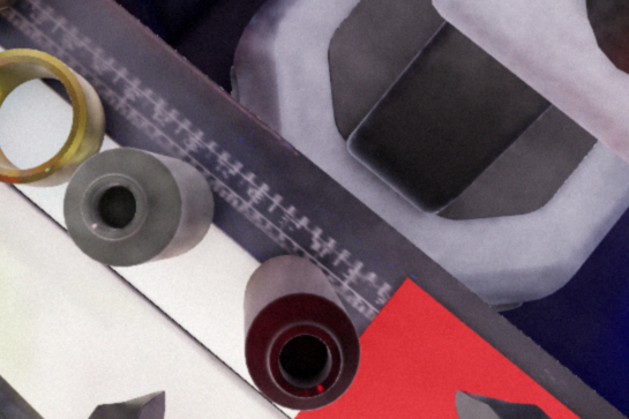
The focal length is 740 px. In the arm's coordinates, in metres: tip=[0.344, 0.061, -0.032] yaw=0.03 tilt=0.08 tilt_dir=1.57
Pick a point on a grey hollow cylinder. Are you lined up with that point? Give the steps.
Grey hollow cylinder: at (119, 210)
Going straight down, the gripper lands at: (301, 354)
Error right in the picture: about -0.079 m
Error up in the picture: about 0.057 m
Picture right, in the arm's axes = (cos(yaw), sin(yaw)) = (cos(0.03), sin(0.03)) = (1.000, 0.030)
Picture up, in the arm's axes = (-sin(yaw), cos(yaw)) = (-0.030, 1.000)
Move = error right * picture right + error up * picture up = -0.079 * (1.000, 0.030) + 0.057 * (-0.030, 1.000) = (-0.081, 0.055) m
New position = tip + move = (0.344, 0.061) + (-0.081, 0.055) = (0.263, 0.116) m
Length of the move = sqrt((-0.081)^2 + 0.055^2) = 0.098 m
Lined up (within 0.02 m)? 0.098 >= 0.02, so no
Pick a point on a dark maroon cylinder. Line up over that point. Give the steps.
Dark maroon cylinder: at (279, 308)
Going straight down, the gripper lands at: (301, 354)
Error right in the picture: about -0.008 m
Error up in the picture: about 0.018 m
Picture right, in the arm's axes = (cos(yaw), sin(yaw)) = (cos(0.03), sin(0.03)) = (1.000, 0.030)
Picture up, in the arm's axes = (-sin(yaw), cos(yaw)) = (-0.030, 1.000)
Move = error right * picture right + error up * picture up = -0.008 * (1.000, 0.030) + 0.018 * (-0.030, 1.000) = (-0.009, 0.018) m
New position = tip + move = (0.344, 0.061) + (-0.009, 0.018) = (0.335, 0.079) m
Length of the move = sqrt((-0.009)^2 + 0.018^2) = 0.02012 m
Lined up before moving (within 0.02 m)? 0.02012 >= 0.02, so no
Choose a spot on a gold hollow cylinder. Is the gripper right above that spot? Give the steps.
Gold hollow cylinder: at (24, 66)
Going straight down, the gripper lands at: (301, 354)
Error right in the picture: about -0.155 m
Error up in the picture: about 0.143 m
Picture right, in the arm's axes = (cos(yaw), sin(yaw)) = (cos(0.03), sin(0.03)) = (1.000, 0.030)
Picture up, in the arm's axes = (-sin(yaw), cos(yaw)) = (-0.030, 1.000)
Move = error right * picture right + error up * picture up = -0.155 * (1.000, 0.030) + 0.143 * (-0.030, 1.000) = (-0.159, 0.138) m
New position = tip + move = (0.344, 0.061) + (-0.159, 0.138) = (0.185, 0.199) m
Length of the move = sqrt((-0.159)^2 + 0.138^2) = 0.211 m
Lined up (within 0.02 m)? 0.211 >= 0.02, so no
